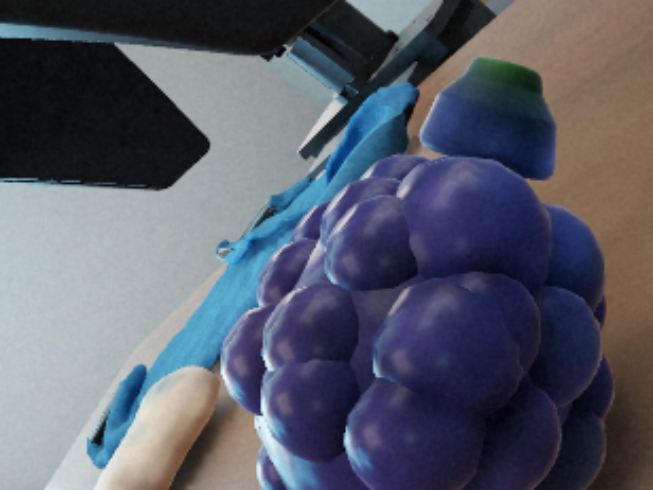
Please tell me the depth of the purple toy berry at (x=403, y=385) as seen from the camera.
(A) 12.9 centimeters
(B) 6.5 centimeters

B

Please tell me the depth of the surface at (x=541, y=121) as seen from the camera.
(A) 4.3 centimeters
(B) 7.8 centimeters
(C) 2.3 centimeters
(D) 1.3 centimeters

B

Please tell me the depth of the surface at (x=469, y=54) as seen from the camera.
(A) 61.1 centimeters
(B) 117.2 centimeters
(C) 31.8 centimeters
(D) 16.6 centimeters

C

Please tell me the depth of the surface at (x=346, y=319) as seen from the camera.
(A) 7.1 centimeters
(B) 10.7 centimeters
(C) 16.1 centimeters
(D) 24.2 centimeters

A

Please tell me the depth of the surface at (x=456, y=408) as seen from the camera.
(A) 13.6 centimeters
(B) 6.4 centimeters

B

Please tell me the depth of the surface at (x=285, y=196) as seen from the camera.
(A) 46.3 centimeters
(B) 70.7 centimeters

A

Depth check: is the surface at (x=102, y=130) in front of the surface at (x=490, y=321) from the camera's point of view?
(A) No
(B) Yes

A

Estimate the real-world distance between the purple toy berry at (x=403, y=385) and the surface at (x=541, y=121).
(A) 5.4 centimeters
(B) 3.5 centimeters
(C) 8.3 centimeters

B

